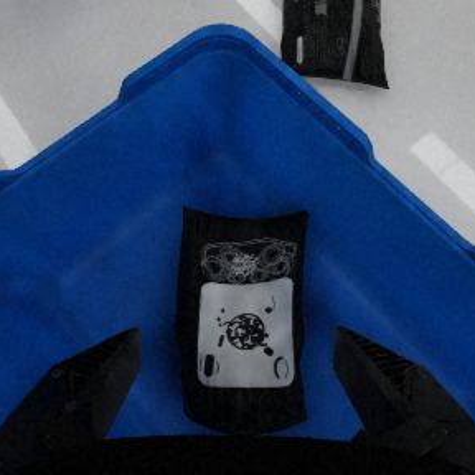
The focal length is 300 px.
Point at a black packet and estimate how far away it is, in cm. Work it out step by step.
Location: (248, 310)
Endpoints: (174, 320), (305, 320)
Apparent size = 305 - 174 = 131 px
True size ~ 8.1 cm
Distance from the camera = focal length * true size / apparent size = 300 * 8.1 / 131 = 18.5 cm
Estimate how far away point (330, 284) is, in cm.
21.5
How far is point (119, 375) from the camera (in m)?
0.128
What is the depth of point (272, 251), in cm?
19.3
